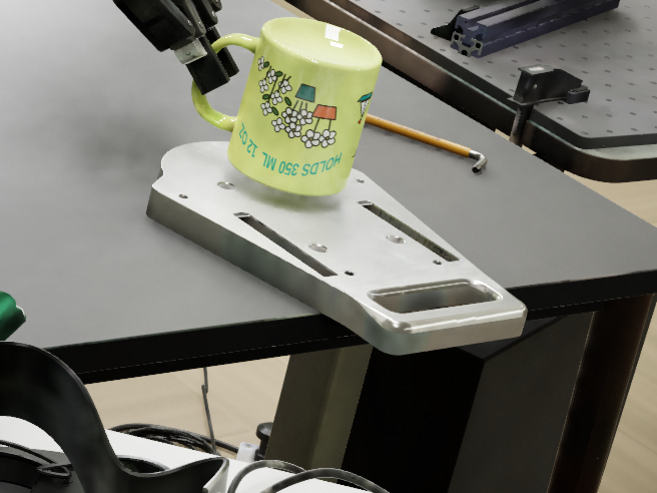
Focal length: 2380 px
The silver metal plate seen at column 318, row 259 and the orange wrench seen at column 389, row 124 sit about 0.35 meters from each other.
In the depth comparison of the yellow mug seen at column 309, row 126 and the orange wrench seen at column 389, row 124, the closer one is the yellow mug.
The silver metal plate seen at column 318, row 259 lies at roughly 1.55 meters from the camera.
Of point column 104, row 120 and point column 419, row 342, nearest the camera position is point column 419, row 342.
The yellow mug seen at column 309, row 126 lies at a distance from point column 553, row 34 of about 0.66 meters.
